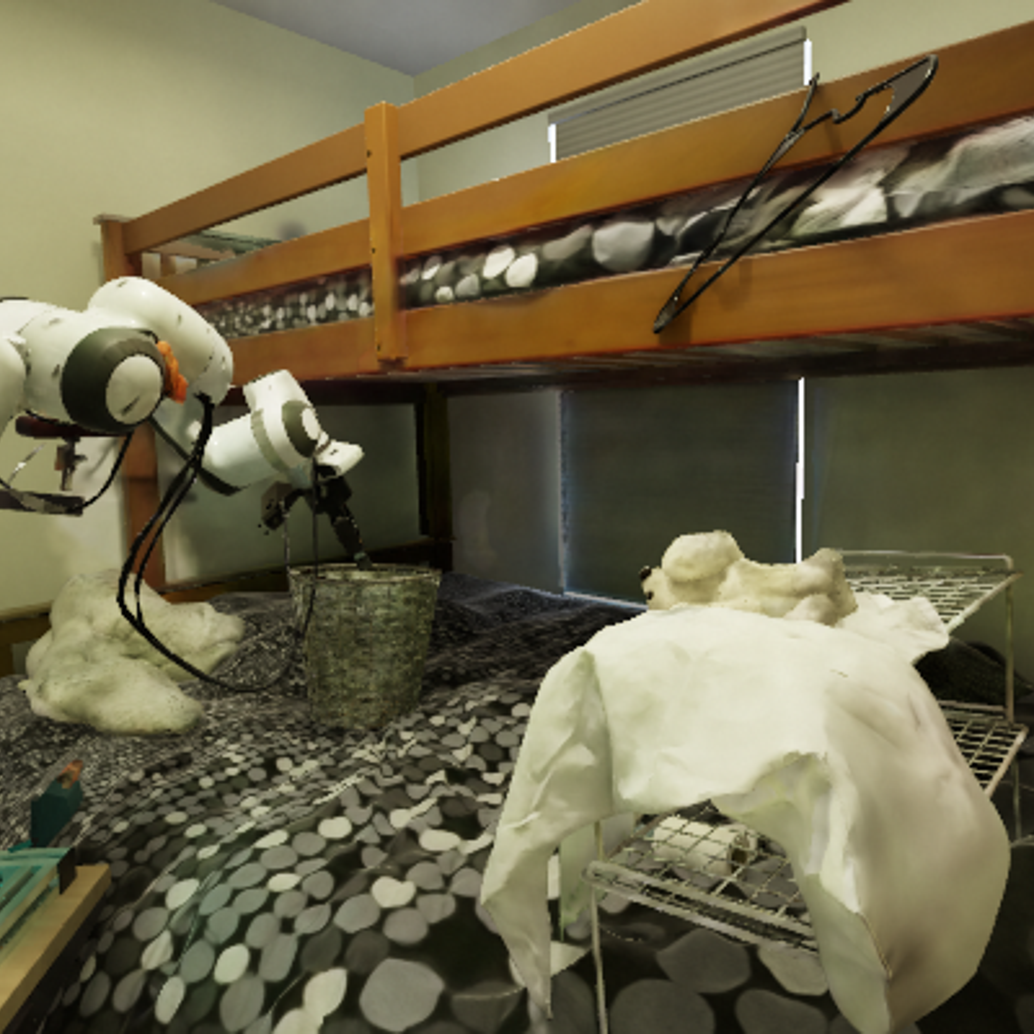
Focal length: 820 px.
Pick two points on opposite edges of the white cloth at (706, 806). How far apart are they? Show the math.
Actual size ≈ 34.9 cm
Opposite edges: (506, 798), (1000, 818)
Apparent size = sqrt((1000 - 506)^2 + (818 - 798)^2) = 494 px
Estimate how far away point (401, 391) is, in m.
2.613
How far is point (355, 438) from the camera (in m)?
2.658
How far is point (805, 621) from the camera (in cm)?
64.4
